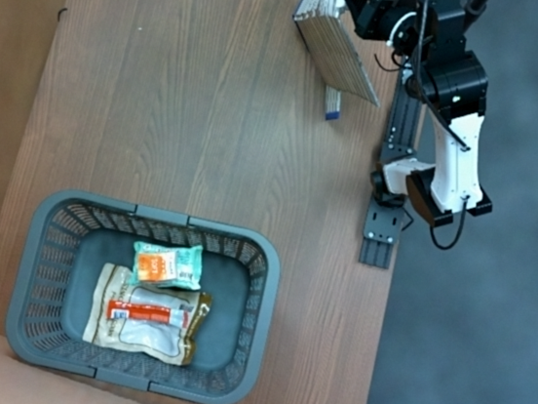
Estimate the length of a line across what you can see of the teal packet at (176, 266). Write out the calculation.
True span ≈ 12.4 cm
Edge pixels: (134, 263), (200, 268)
Span in pixels = sqrt((200 - 134)^2 + (268 - 263)^2) = 66 px
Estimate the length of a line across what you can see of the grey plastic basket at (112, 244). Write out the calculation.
True span ≈ 43.5 cm
Edge pixels: (18, 268), (269, 326)
Span in pixels = sqrt((269 - 18)^2 + (326 - 268)^2) = 258 px
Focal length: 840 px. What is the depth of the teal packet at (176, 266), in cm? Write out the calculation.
Depth = focal length * true span / span in pixels = 840 * 12.4 / 66 = 157.8 cm
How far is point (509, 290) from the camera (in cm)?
239.0
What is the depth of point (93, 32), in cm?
180.1
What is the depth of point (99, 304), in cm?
164.3
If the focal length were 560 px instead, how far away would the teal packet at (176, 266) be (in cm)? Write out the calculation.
Depth = focal length * true span / span in pixels = 560 * 12.4 / 66 = 105.2 cm
